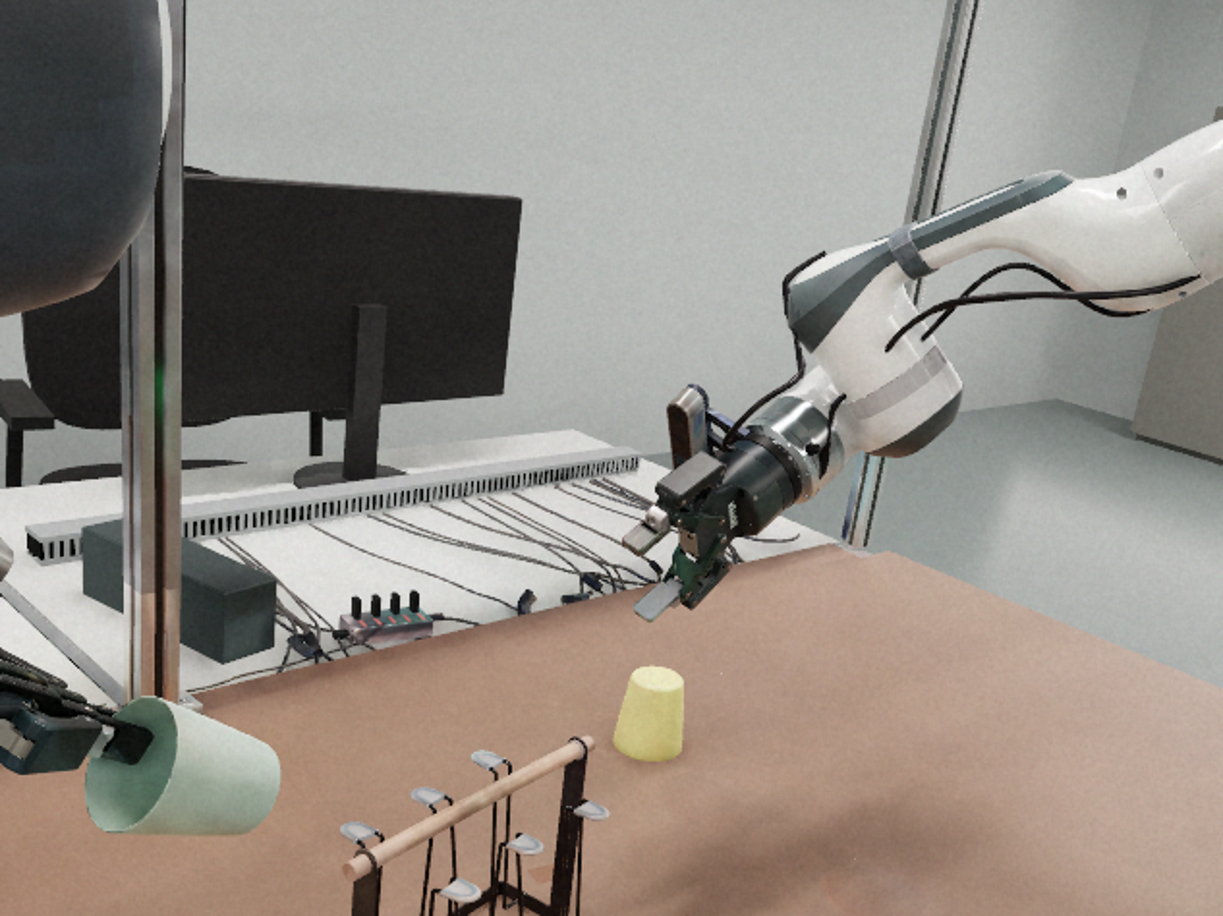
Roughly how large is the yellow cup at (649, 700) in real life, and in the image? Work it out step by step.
Real span ≈ 10.1 cm
Opposite edges: (646, 761), (652, 667)
Span in the image = √((652 − 646)² + (761 − 667)²) = 94 px
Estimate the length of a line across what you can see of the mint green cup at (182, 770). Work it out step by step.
Real span ≈ 7.3 cm
Opposite edges: (180, 836), (185, 707)
Span in the image = √((185 − 180)² + (836 − 707)²) = 129 px
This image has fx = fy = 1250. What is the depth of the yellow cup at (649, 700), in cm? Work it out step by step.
Distance = focal length × real span ÷ span in the image = 1250 × 10.1 ÷ 94 = 134.3 cm
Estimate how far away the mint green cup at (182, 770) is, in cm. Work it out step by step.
Distance = focal length × real span ÷ span in the image = 1250 × 7.3 ÷ 129 = 70.7 cm
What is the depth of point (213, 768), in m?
0.702
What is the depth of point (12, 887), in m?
1.005
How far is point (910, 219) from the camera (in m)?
1.955
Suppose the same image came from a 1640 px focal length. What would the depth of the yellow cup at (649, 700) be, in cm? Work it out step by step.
Distance = focal length × real span ÷ span in the image = 1640 × 10.1 ÷ 94 = 176.2 cm
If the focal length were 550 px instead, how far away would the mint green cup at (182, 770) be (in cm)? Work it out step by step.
Distance = focal length × real span ÷ span in the image = 550 × 7.3 ÷ 129 = 31.1 cm
